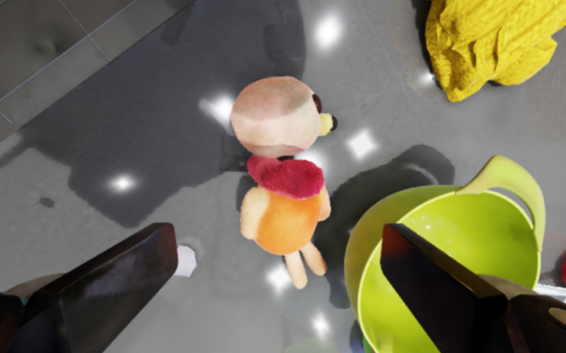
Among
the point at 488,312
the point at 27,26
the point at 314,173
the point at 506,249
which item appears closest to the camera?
the point at 488,312

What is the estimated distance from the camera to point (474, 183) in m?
0.145

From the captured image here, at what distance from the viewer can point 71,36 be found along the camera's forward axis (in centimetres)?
97.1

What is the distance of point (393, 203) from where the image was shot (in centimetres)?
16.9

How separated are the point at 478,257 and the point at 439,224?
0.050 meters

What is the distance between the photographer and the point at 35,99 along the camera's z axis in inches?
39.86

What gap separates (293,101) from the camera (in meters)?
0.145

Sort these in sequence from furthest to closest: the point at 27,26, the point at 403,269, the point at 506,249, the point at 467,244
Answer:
the point at 27,26 > the point at 467,244 > the point at 506,249 > the point at 403,269

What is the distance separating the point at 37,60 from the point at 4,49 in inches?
5.62

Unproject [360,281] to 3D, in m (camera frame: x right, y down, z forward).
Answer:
(0.068, 0.091, 0.154)

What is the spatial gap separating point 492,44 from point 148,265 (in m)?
0.316

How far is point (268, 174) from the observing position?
153 millimetres

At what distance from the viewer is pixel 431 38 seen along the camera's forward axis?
195 mm

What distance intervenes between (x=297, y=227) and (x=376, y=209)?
0.086m

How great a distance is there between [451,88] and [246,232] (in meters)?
0.291

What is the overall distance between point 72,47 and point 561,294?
184.5cm

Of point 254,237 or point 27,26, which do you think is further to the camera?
point 27,26

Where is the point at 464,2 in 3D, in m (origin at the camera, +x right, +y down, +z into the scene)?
(0.173, -0.163, 0.162)

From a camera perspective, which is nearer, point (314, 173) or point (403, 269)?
point (403, 269)

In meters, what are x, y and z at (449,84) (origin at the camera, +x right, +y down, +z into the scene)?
(0.203, -0.110, 0.208)

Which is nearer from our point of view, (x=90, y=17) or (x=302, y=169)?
(x=302, y=169)

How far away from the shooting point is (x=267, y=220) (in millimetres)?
164

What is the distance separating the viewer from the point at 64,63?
991mm
